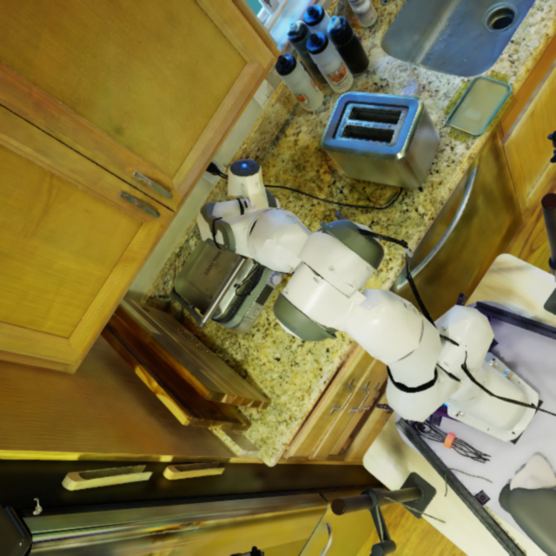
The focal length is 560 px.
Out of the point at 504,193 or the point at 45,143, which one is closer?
the point at 45,143

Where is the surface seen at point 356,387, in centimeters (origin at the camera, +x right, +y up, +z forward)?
(24.1, -33.8, 170.7)

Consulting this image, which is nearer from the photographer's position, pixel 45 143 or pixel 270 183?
pixel 45 143

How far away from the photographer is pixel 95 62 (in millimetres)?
1001

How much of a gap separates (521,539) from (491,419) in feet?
0.92

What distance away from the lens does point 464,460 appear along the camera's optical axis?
1352 mm

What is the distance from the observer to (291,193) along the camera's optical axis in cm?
177.6

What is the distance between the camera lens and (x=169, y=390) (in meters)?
1.41

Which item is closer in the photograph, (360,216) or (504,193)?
(360,216)

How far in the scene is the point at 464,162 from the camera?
1.53m

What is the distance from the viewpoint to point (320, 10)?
1.65 meters

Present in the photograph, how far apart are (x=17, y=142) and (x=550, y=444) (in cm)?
127.9

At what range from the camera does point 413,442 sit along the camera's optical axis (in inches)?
55.00

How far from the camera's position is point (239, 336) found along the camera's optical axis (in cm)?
171.2

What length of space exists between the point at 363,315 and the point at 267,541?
82.9 centimetres

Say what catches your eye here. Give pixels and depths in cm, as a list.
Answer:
- silver toaster [393,129]: 144.6 cm
- shallow rectangular container [487,110]: 152.9 cm
- wooden cutting board [228,385]: 147.0 cm
- white bottle [313,96]: 176.5 cm

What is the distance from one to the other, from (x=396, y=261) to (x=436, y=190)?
225 mm

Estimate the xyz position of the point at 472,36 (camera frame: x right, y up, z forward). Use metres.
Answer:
(0.669, 0.833, 1.914)
